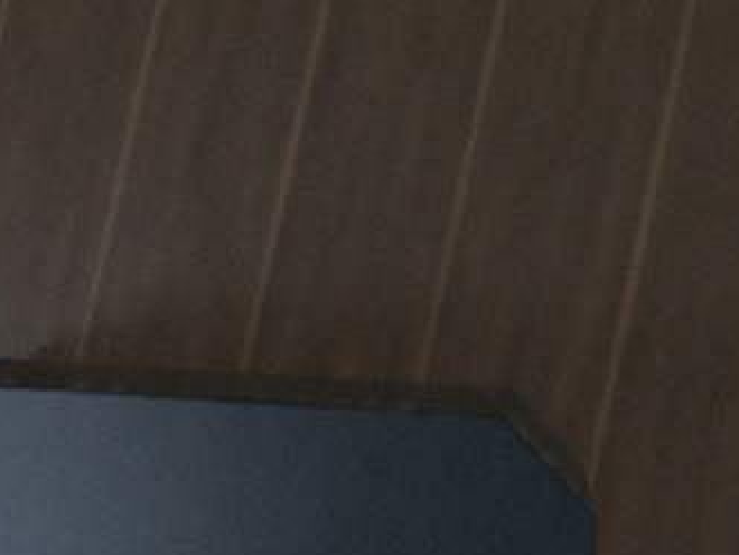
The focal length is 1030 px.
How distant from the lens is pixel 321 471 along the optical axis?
28.10 inches

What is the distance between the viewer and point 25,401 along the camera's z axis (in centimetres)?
75.0

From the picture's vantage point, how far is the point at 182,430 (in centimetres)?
73.0

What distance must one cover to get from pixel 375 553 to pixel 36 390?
0.887 feet

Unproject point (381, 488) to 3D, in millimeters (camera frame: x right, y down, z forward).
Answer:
(8, 143, 707)

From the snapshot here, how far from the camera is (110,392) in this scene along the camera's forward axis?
74.0 cm

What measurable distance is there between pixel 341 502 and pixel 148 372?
0.262 meters

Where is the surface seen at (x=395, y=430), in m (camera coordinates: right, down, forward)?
(0.017, 0.104, 0.706)

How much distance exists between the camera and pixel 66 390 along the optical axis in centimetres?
74.5

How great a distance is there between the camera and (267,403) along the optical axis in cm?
72.1

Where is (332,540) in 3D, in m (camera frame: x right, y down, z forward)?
(-0.026, 0.179, 0.712)

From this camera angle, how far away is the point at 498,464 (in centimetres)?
69.5

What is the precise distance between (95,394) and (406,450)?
8.97 inches

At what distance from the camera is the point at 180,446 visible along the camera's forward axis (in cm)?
73.0

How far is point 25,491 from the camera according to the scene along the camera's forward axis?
74.9 centimetres
